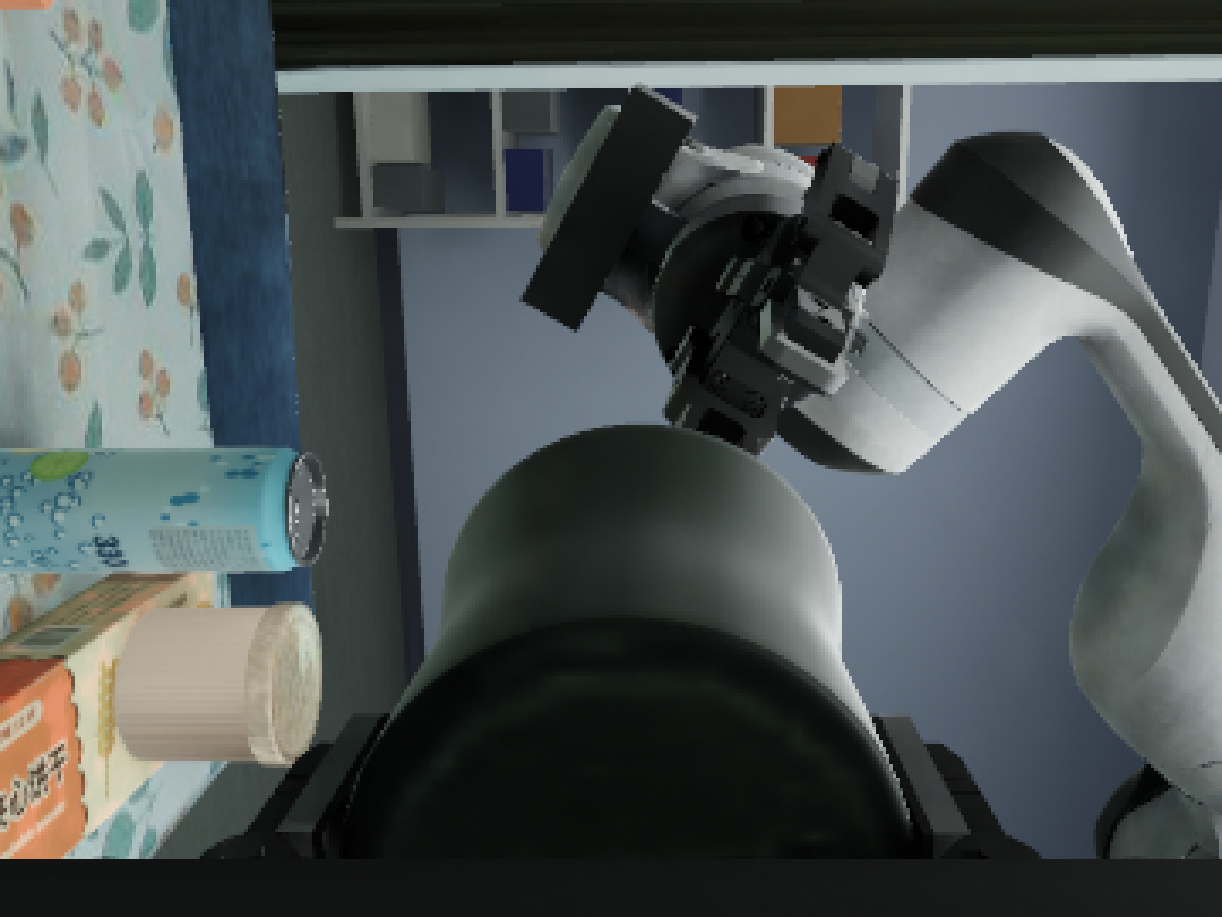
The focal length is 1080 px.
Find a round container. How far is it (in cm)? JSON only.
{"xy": [171, 674], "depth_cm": 51.5}
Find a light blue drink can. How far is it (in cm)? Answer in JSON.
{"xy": [144, 497], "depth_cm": 45.8}
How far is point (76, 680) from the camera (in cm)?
48.1
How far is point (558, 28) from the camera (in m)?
1.082
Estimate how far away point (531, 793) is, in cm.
14.9
